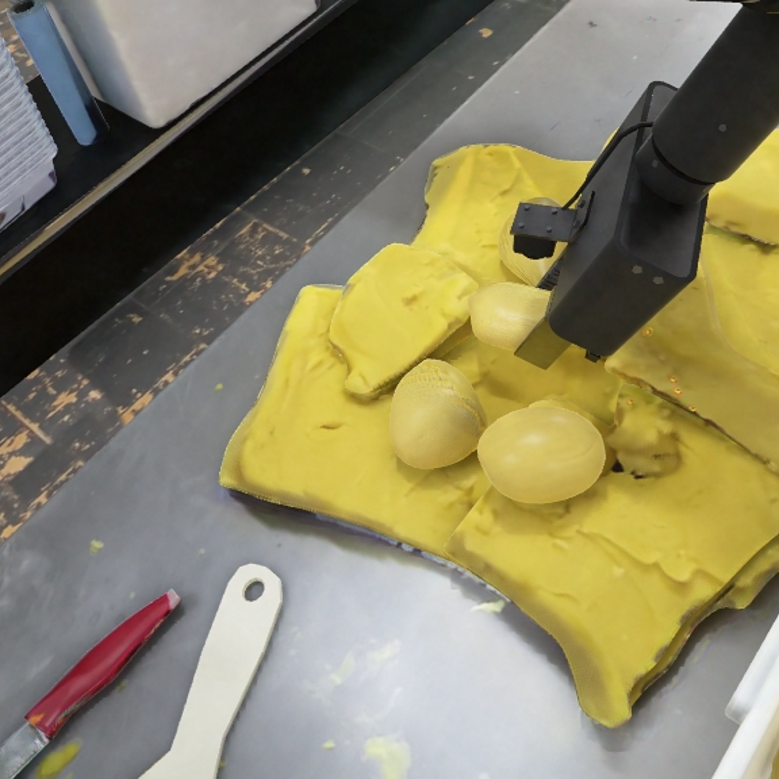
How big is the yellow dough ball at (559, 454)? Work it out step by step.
Real span: about 7.2 cm
Edges: (477, 454), (605, 454)
Apparent span = 605 - 477 = 128 px
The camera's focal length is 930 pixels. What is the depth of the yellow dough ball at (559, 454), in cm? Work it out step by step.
Depth = focal length * real span / apparent span = 930 * 7.2 / 128 = 52.3 cm
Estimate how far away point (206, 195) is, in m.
1.898
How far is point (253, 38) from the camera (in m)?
1.813
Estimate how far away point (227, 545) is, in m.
0.616
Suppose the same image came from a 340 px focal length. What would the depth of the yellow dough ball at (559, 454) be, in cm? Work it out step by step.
Depth = focal length * real span / apparent span = 340 * 7.2 / 128 = 19.1 cm
